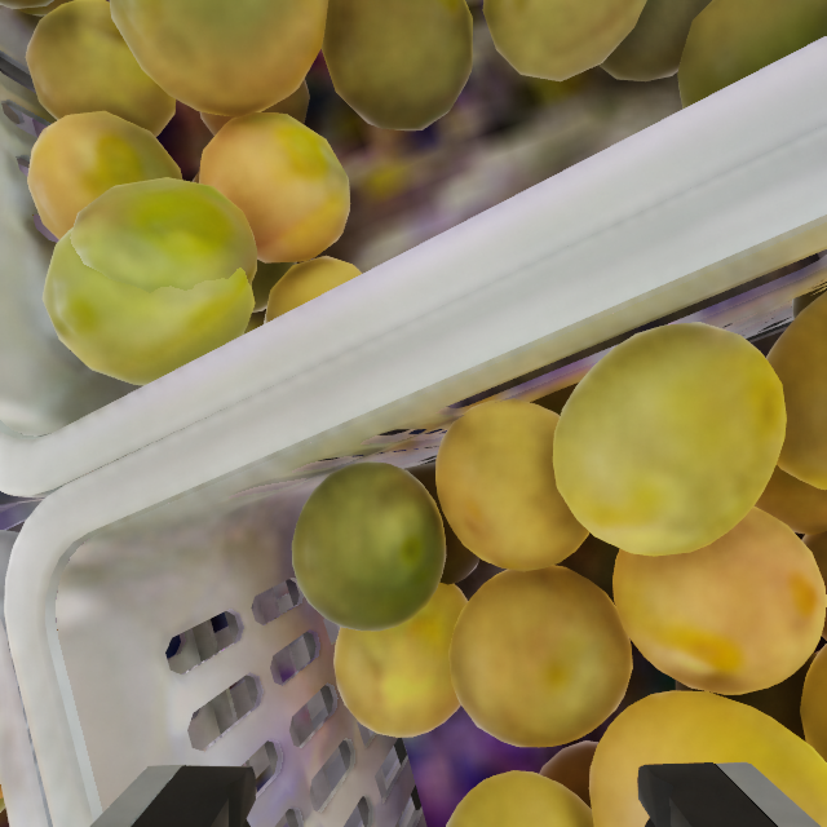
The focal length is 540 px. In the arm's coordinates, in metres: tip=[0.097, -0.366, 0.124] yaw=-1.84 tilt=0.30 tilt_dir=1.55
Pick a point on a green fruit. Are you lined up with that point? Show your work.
Green fruit: pixel (383, 545)
Going straight down, the gripper lands at: (525, 599)
Error right in the image ≈ -0.042 m
Error up in the image ≈ 0.018 m
Image right, in the arm's axes = (cos(yaw), sin(yaw)) = (cos(-1.84), sin(-1.84)) = (-0.266, -0.964)
Image up, in the arm's axes = (-sin(yaw), cos(yaw)) = (0.964, -0.266)
Move = error right × image right + error up × image up = -0.042 × (-0.266, -0.964) + 0.018 × (0.964, -0.266) = (0.029, 0.036) m
New position = tip + move = (0.097, -0.366) + (0.029, 0.036) = (0.126, -0.330) m
Distance to move = √(0.029² + 0.036²) = 0.046 m
Lined up (within 0.02 m)? 0.046 ≥ 0.02, so no
